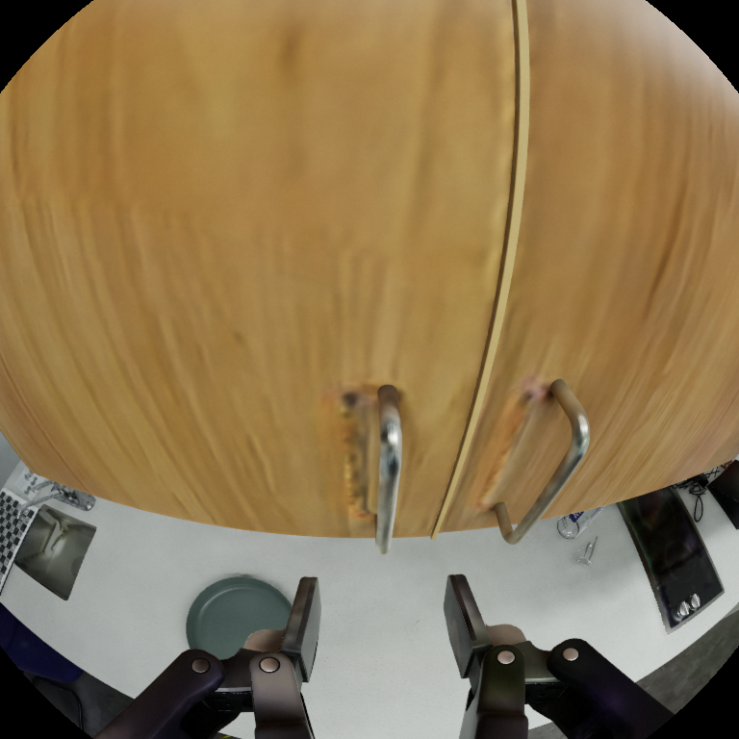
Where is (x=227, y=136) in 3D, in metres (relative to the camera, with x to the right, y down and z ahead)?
(-0.043, -0.071, 0.072)

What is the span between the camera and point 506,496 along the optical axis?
183 mm

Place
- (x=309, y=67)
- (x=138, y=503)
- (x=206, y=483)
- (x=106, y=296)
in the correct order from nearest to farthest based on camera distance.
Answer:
(x=309, y=67), (x=106, y=296), (x=206, y=483), (x=138, y=503)

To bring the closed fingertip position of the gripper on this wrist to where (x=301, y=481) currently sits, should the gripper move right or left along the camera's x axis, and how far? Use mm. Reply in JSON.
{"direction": "left", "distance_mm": 43}

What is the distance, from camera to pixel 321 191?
8.4 centimetres

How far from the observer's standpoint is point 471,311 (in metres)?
0.107

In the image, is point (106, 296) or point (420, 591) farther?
point (420, 591)

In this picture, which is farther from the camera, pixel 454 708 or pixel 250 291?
pixel 454 708

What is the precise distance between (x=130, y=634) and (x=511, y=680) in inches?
33.54

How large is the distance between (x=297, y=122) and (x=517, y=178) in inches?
2.67

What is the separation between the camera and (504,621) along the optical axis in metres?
0.483

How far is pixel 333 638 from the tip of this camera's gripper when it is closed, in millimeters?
593

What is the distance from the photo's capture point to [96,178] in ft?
0.235

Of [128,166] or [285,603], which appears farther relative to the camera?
[285,603]

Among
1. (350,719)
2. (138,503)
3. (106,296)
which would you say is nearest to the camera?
(106,296)

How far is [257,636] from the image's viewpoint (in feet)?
0.223

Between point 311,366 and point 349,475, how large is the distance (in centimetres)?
7.1

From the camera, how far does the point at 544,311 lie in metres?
0.109

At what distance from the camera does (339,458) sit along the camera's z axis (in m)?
0.152

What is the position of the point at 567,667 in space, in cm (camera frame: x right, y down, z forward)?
(5.2, 7.8, 4.5)

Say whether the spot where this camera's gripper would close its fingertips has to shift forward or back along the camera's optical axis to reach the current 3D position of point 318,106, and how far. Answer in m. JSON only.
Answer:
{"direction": "back", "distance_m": 0.034}

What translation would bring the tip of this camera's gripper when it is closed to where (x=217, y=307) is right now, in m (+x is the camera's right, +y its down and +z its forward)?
(-0.061, -0.109, 0.003)

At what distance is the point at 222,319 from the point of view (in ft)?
0.357

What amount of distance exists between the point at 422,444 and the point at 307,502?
8.3cm

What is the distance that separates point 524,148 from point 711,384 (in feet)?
0.722

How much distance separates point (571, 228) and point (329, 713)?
74.6 cm

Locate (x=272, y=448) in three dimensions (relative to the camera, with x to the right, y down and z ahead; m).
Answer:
(-0.048, 0.039, 0.149)
